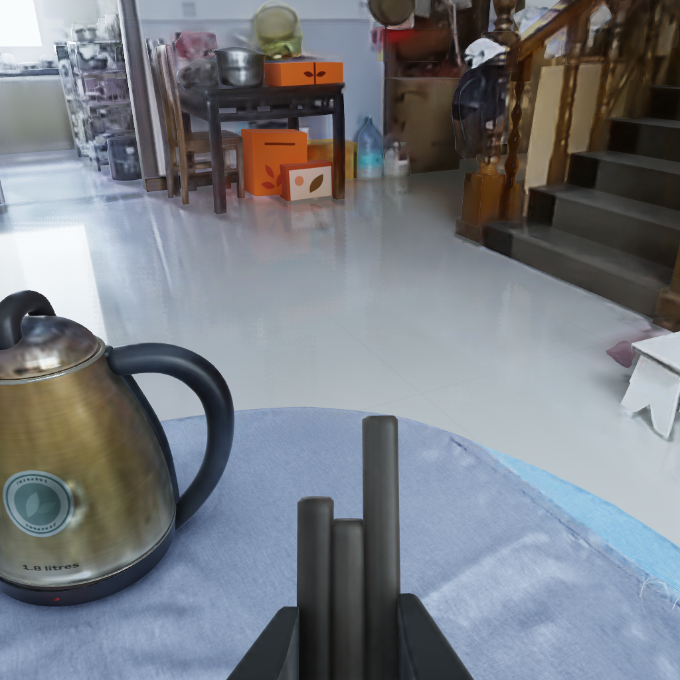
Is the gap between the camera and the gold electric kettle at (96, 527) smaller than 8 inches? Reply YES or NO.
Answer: NO
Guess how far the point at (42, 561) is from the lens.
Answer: Somewhere near 18.8 inches.
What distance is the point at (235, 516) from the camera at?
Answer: I'd estimate 23.4 inches.
